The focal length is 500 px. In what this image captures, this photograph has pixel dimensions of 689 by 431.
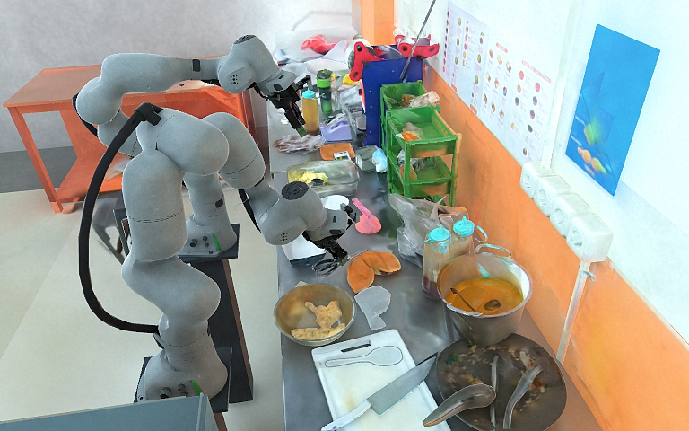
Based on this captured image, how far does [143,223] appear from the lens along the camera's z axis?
96.7 centimetres

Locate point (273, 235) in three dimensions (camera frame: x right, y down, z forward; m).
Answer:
(-0.183, 0.052, 1.274)

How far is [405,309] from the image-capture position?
4.926ft

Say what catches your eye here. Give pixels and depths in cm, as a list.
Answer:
- tall blue box (378, 69): 207.0 cm
- white cutting board (344, 385): 126.6 cm
- green tumbler (324, 86): 269.7 cm
- green rack (442, 142): 160.0 cm
- orange towel (361, 263): 162.4 cm

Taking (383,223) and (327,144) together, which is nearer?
(383,223)

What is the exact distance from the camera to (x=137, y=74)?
4.588 feet

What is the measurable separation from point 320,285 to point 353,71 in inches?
40.15

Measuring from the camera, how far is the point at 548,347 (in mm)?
1361

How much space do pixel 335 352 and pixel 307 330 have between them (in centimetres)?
11.0

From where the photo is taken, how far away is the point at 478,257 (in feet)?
4.788

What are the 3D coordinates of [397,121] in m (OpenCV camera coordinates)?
(0.197, -0.347, 1.835)

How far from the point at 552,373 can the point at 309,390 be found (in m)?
0.599

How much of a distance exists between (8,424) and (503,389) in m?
1.008

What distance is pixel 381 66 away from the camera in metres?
2.066

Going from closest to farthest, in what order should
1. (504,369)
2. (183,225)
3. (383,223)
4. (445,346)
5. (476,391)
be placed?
(183,225) < (476,391) < (504,369) < (445,346) < (383,223)

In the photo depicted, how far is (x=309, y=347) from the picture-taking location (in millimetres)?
1391

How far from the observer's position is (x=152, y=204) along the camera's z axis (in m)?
0.950

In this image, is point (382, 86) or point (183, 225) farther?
point (382, 86)
